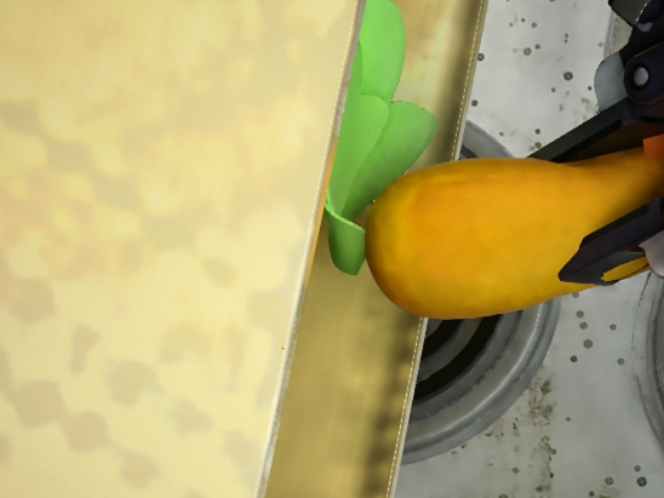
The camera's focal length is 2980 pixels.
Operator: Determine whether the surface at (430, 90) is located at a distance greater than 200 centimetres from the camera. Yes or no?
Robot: No.
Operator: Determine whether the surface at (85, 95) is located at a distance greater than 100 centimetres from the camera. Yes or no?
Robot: No.
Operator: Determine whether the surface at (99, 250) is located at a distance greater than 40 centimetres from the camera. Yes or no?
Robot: Yes.
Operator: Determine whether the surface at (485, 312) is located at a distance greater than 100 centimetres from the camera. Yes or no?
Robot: No.
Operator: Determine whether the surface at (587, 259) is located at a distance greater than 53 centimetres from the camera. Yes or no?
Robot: Yes.
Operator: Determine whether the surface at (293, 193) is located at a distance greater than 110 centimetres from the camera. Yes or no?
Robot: No.
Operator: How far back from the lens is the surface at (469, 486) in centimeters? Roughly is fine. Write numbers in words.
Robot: One hundred three centimetres.
